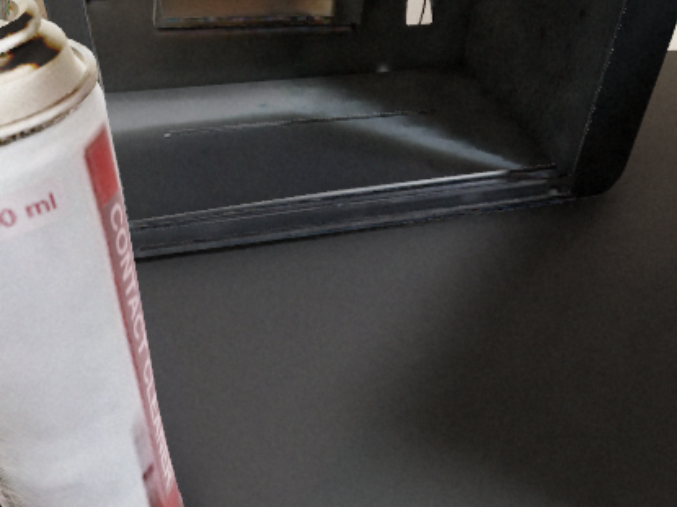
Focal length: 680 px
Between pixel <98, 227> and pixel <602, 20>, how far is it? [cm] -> 28.4 cm
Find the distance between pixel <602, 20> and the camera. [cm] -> 33.3 cm
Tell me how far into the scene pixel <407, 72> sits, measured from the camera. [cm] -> 48.2 cm
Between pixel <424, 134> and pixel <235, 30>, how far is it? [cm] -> 13.8 cm
